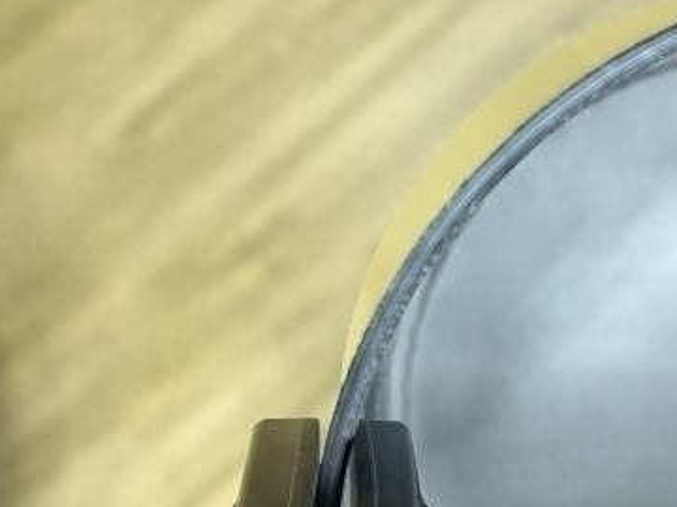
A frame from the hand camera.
Q: Checking: how far is point (40, 412) from my camera right now? (in centimeters) Return JSON.
A: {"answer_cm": 26.3}
Q: Is it point (117, 138) or point (542, 494) that's closer to the camera? Return JSON.
A: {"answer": "point (542, 494)"}
Q: Does the camera see point (247, 263) from a shorter distance than point (386, 442)? Return JSON.
A: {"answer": false}
Q: distance from camera to point (354, 19)? (in centimeters) Return JSON.
A: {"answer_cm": 24.8}
Q: What depth would a depth sensor at the camera report for point (538, 273)? (in centimeters) Return JSON.
A: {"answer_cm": 18.7}
